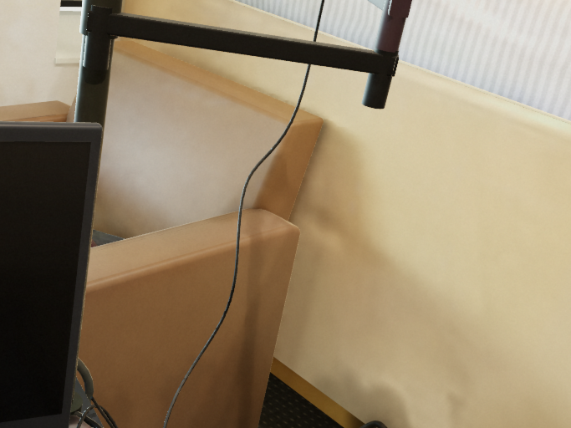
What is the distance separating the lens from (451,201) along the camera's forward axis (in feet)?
5.205

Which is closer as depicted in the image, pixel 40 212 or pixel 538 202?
pixel 40 212

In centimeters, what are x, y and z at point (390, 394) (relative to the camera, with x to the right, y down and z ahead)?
(20.4, 35.5, 173.9)

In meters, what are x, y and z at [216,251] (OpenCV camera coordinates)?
(-0.118, 0.064, 1.512)

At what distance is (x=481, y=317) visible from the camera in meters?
1.570

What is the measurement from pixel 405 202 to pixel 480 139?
197 mm

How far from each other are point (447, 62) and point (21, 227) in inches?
44.39

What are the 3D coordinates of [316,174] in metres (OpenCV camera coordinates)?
(0.061, -0.080, 1.810)

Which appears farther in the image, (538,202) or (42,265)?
(538,202)

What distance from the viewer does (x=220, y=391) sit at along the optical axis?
168.1cm

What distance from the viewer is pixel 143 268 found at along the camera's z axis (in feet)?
4.560

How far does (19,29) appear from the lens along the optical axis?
2.075m

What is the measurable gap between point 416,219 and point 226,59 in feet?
1.959

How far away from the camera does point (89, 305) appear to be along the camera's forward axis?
131.5 cm

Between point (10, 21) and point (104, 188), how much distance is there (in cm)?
49.5

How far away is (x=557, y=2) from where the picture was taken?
4.680 ft

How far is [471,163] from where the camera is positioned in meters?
1.549

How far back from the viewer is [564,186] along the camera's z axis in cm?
143.4

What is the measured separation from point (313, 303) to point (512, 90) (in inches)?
24.36
